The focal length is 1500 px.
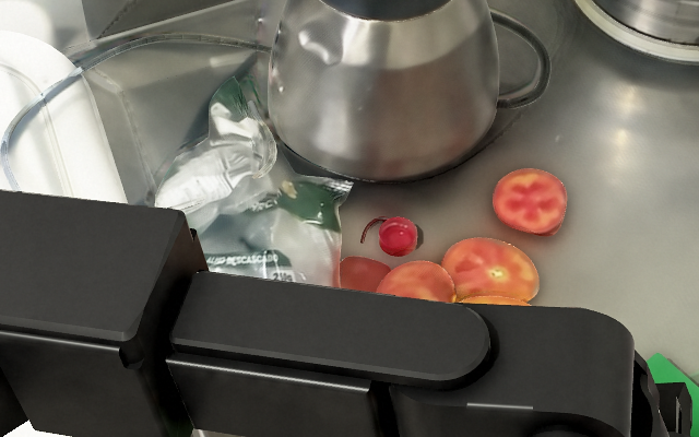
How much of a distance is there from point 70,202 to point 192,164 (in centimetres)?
38.0

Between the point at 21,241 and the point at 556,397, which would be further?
the point at 21,241

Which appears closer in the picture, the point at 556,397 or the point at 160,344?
the point at 556,397

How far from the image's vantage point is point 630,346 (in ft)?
2.299

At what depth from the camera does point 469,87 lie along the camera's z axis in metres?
1.111

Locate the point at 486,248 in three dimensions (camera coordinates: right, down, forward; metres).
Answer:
(0.102, 0.022, 1.116)

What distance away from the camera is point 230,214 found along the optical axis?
3.481ft

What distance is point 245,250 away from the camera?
106.4 cm

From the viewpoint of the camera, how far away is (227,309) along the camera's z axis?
0.709 m

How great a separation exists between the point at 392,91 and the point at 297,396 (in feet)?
1.393

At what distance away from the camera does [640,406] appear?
71.8cm

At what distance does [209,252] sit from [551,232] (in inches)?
10.12

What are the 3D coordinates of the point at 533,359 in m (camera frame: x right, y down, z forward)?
(0.084, 0.064, 0.681)

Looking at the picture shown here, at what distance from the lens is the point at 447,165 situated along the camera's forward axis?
3.811ft

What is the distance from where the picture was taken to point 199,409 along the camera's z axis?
73.3 centimetres

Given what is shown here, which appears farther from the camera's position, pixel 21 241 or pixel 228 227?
pixel 228 227
